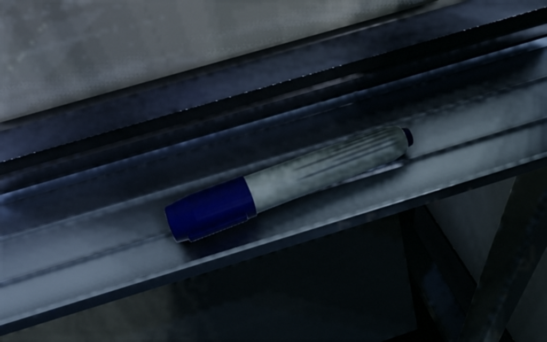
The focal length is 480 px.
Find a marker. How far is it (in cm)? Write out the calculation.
Location: (220, 209)
Edges: (169, 226), (411, 133)
Apparent size = √((411 - 169)² + (226 - 133)²) = 259 px
Actual size ≈ 12.2 cm
Distance from the camera = focal length · actual size / apparent size = 480 · 12.2 / 259 = 22.6 cm
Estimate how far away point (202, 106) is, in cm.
25.5
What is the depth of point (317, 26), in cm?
24.4
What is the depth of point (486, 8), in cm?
25.6
